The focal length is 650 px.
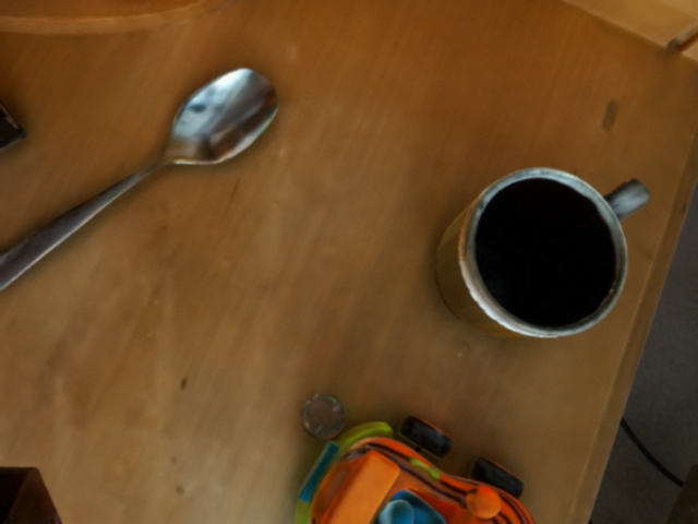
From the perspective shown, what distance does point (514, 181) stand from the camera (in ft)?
0.95

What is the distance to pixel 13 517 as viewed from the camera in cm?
7.9

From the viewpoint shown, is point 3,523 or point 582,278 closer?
point 3,523

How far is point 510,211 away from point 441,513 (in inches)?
6.16

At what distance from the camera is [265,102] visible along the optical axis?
1.158 feet

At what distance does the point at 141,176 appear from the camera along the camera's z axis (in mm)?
341

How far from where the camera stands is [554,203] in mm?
316

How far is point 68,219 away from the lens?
33.5 cm

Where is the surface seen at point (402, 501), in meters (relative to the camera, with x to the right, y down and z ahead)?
(0.024, 0.109, 0.296)

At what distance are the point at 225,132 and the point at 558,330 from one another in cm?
20.3

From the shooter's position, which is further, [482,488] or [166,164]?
[166,164]

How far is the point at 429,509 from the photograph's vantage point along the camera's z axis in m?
0.30

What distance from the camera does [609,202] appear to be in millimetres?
299

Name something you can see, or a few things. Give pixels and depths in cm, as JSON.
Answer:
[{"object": "coin", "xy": [331, 416], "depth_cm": 34.4}, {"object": "cup", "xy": [558, 246], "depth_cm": 34.1}, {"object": "metal spoon", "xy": [211, 126], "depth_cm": 35.9}]

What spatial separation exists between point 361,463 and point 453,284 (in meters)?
0.09

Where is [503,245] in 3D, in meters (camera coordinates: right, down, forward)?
(0.086, -0.009, 0.364)

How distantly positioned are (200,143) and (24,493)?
0.29 meters

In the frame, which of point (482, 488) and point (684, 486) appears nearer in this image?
point (684, 486)
